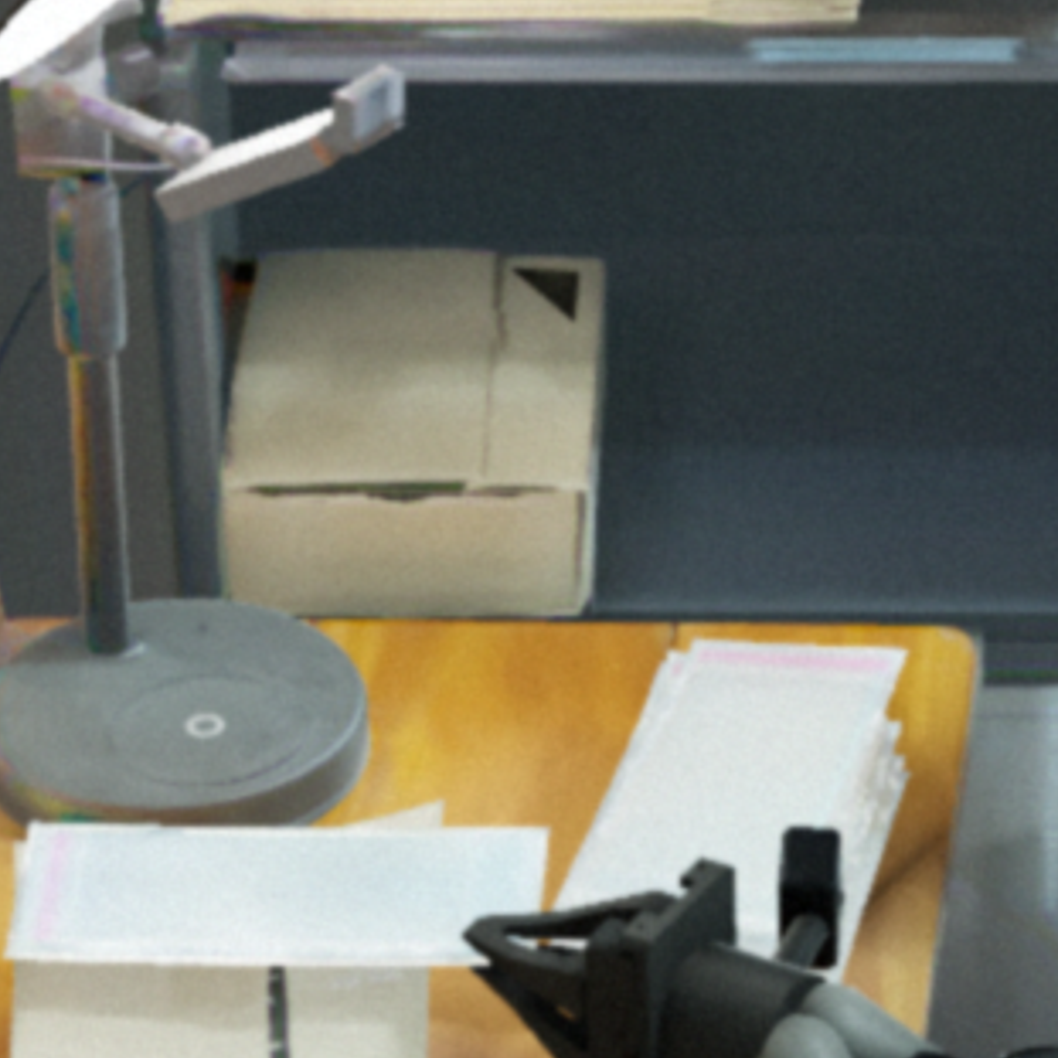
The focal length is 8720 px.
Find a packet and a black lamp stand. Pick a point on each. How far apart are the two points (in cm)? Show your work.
Packet: at (100, 882), depth: about 341.5 cm
Black lamp stand: at (209, 729), depth: about 364.1 cm
Gap across the image: about 6.8 cm
Depth gap = 364.1 - 341.5 = 22.6 cm
Total distance = sqrt(gap across the image^2 + depth gap^2) = sqrt(6.8^2 + 22.6^2) = 23.6 cm
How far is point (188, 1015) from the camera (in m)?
3.397
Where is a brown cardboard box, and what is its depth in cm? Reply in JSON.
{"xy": [352, 474], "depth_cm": 376.7}
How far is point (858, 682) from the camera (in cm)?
359.6
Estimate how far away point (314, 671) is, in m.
3.674
